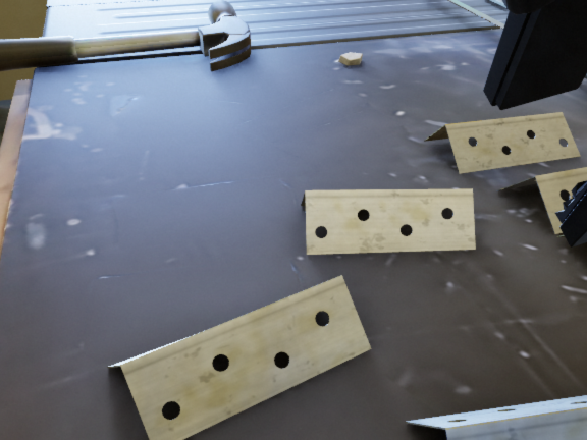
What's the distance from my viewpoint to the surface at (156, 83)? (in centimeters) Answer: Somewhere near 46.7cm.
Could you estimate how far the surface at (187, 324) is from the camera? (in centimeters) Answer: Maybe 23.6cm.
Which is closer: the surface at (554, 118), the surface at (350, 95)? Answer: Closer: the surface at (554, 118)
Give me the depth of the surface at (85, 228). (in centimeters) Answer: It's about 29.5cm away.
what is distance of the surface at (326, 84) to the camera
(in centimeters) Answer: 46.3cm, roughly.
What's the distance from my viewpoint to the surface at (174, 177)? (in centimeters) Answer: 33.8cm from the camera.
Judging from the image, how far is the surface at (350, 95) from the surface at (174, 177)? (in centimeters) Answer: Estimated: 16.6cm.
